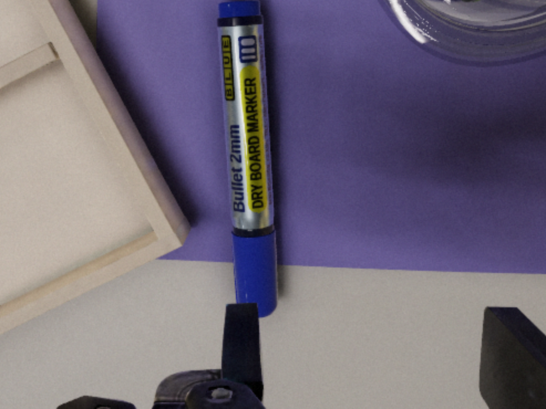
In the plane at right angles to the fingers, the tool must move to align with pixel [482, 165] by 0.08 m to the right and 0.01 m up.
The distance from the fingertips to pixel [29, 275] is 0.18 m.
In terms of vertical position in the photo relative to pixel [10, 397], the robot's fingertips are further up.
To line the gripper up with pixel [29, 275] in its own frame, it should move 0.12 m to the left and 0.04 m down.
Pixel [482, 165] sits 0.30 m from the camera.
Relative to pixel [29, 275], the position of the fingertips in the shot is lower.
